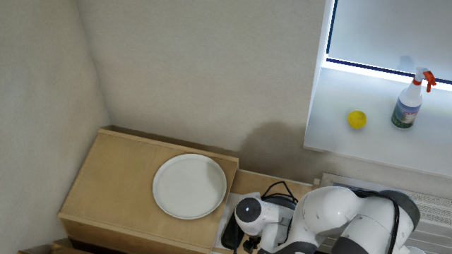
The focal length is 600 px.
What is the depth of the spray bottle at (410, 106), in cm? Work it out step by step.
Physical span ≈ 8.4 cm
Edge pixels: (397, 101), (419, 109)
Span in pixels = √((419 - 397)² + (109 - 101)²) = 23 px
Depth = focal length · physical span / span in pixels = 600 · 8.4 / 23 = 219.1 cm
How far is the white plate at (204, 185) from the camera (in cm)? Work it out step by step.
Physical span ≈ 26.4 cm
Edge pixels: (152, 186), (226, 186)
Span in pixels = 226 - 152 = 74 px
Depth = focal length · physical span / span in pixels = 600 · 26.4 / 74 = 214.1 cm
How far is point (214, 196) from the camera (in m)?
2.108
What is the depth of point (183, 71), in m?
2.048
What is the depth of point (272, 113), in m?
2.103
